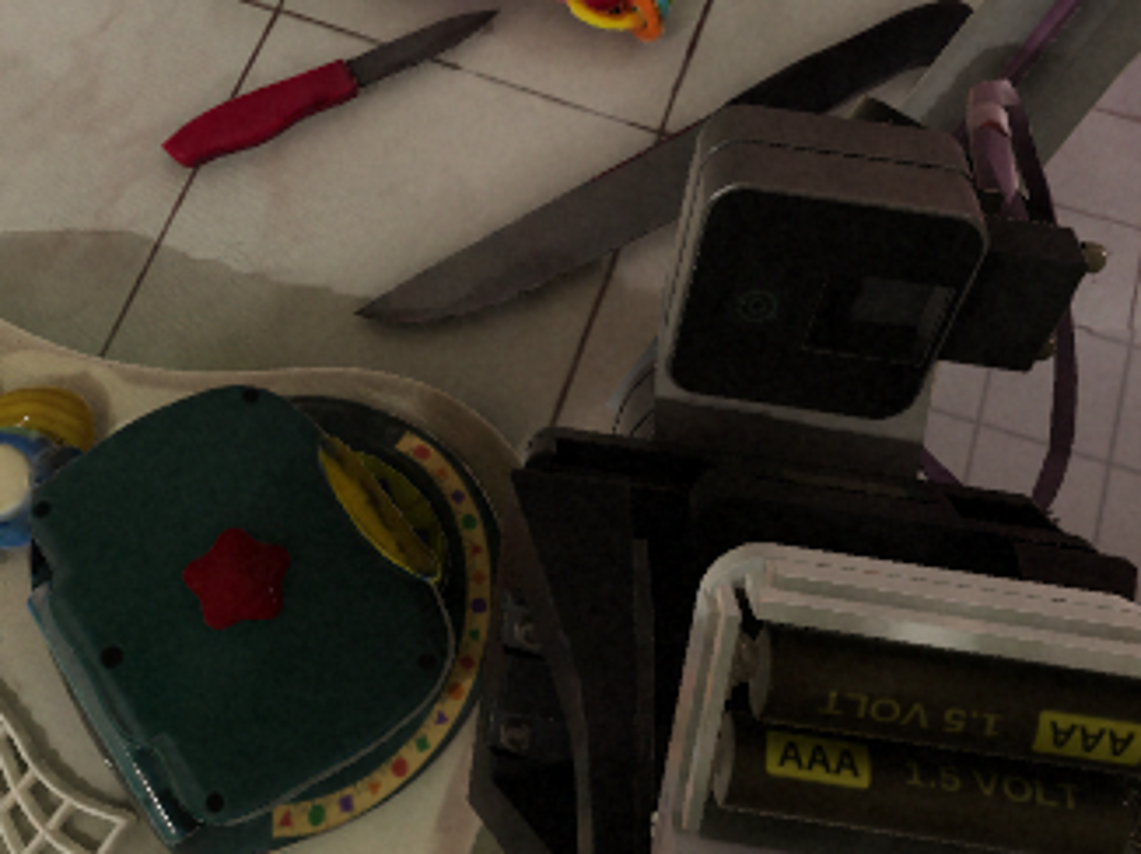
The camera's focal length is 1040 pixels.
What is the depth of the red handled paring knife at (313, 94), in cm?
50.9
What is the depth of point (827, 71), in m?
0.500
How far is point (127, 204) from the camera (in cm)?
50.0
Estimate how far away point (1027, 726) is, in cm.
10.7
